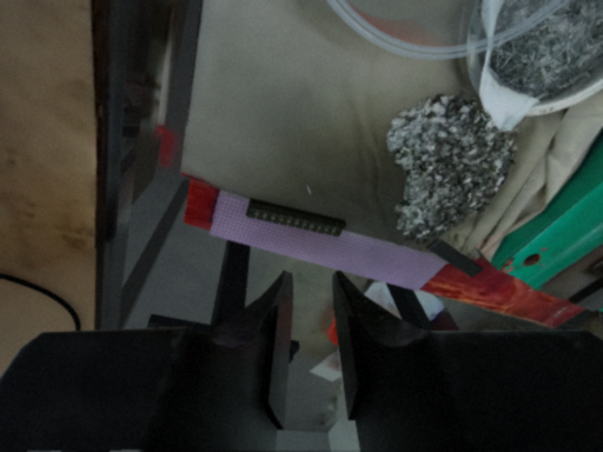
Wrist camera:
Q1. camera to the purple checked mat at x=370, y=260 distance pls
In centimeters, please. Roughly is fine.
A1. Somewhere near 30 centimeters.

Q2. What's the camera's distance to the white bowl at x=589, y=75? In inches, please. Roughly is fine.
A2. Somewhere near 8 inches.

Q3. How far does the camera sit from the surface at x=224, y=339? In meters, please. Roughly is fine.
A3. 0.07 meters or so.

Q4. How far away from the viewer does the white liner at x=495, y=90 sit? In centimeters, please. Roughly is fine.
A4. 18 centimeters, roughly.

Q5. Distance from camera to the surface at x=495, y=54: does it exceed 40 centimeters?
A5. No

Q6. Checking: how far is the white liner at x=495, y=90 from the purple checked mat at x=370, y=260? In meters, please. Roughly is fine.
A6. Best guess: 0.19 meters.

